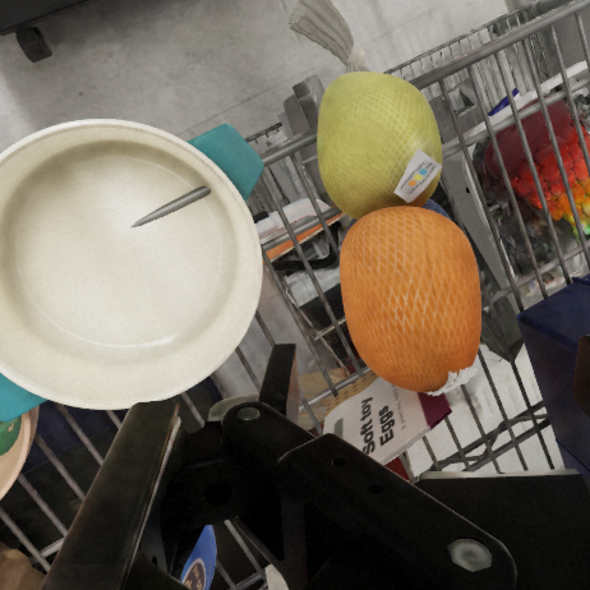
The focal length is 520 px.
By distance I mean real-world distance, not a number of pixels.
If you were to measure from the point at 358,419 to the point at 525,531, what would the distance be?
190 millimetres

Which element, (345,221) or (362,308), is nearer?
(362,308)

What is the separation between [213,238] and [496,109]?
0.790 m

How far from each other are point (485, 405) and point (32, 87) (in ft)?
3.794

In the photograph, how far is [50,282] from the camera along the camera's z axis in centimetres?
27.2

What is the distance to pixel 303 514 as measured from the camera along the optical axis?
9.1 centimetres

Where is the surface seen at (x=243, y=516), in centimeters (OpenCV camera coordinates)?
(-1.1, 4.9, 11.7)

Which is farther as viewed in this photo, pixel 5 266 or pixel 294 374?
pixel 5 266

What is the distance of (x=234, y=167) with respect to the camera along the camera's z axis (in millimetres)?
233

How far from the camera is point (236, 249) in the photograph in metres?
0.286

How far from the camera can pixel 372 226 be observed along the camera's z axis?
0.213 metres

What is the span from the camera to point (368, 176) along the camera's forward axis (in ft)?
0.721

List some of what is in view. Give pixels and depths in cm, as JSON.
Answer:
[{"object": "white bowl", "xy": [47, 312], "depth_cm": 27.5}]

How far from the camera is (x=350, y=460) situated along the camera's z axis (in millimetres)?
89

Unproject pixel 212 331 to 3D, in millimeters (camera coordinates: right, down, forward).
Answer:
(-43, 19, 279)

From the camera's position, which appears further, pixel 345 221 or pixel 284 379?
pixel 345 221

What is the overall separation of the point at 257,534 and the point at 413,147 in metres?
0.163

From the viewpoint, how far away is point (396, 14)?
38.20 inches
